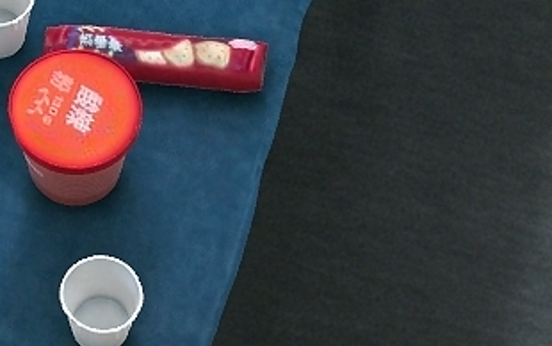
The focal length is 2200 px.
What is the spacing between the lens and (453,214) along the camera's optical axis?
113.64 inches

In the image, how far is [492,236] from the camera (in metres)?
2.879

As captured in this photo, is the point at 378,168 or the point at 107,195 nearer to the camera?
the point at 107,195

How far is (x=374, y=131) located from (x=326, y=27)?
16.3cm

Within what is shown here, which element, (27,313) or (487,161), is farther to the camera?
(487,161)

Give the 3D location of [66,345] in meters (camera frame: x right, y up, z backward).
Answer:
(-0.189, -0.155, -1.980)

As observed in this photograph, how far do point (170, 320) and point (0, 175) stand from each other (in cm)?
21.0

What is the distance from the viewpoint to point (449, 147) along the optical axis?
2924 millimetres

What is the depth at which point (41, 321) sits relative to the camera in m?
1.987

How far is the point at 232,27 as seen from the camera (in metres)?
2.120

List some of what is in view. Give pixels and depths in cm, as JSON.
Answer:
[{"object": "red snack packet", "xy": [212, 61], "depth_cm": 206.1}]

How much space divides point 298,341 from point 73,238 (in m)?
0.822

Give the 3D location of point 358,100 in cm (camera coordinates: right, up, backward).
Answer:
(11.1, 9.6, -293.9)

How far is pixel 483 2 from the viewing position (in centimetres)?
301.4

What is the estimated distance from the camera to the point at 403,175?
9.521 feet

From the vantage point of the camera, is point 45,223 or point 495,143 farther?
point 495,143

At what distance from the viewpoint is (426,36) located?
9.796 ft

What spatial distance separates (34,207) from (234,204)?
18.5 cm
